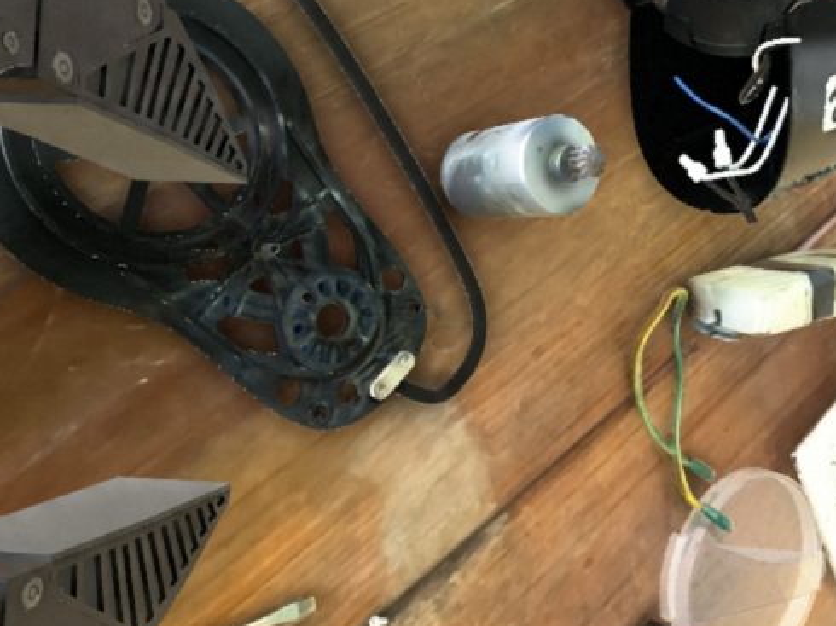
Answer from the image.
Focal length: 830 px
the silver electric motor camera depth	29.1 cm.
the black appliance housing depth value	41.6 cm.
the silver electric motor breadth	3.5 cm.
